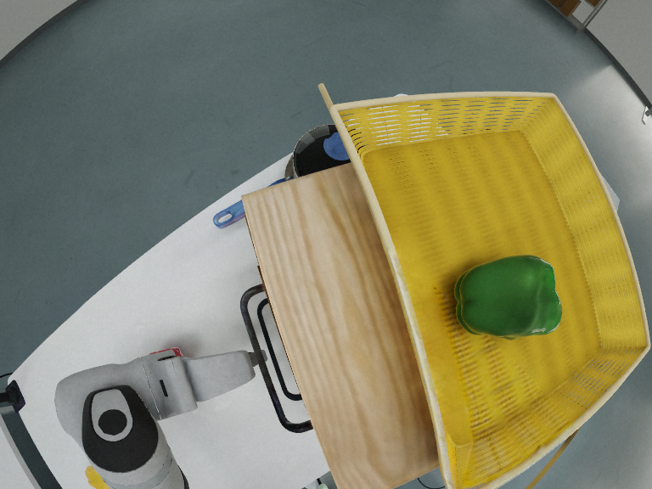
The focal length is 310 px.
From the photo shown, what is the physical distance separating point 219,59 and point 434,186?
6.450 feet

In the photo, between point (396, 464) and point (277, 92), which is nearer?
point (396, 464)

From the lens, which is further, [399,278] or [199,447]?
[199,447]

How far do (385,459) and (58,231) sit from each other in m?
1.93

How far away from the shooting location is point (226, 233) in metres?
0.62

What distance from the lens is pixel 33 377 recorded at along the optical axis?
47.8 centimetres

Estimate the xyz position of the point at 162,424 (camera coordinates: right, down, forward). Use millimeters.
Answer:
(-339, 374, 503)

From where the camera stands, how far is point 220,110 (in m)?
1.57

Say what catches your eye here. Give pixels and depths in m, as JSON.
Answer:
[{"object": "green bell pepper", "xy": [523, 284], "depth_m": 0.220}, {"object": "pan", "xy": [239, 208], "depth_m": 0.530}, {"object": "yellow basket", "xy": [505, 379], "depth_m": 0.260}]

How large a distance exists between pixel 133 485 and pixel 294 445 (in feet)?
1.26

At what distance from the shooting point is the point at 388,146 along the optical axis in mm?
317

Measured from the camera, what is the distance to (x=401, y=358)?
271mm

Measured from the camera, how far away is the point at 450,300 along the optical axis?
0.912 ft

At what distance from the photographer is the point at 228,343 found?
1.857 ft

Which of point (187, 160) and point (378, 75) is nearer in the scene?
point (187, 160)

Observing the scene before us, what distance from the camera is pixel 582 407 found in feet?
0.69

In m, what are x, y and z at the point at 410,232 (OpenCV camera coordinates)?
(0.082, -0.012, 0.292)

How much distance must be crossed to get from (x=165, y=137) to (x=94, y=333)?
1309mm
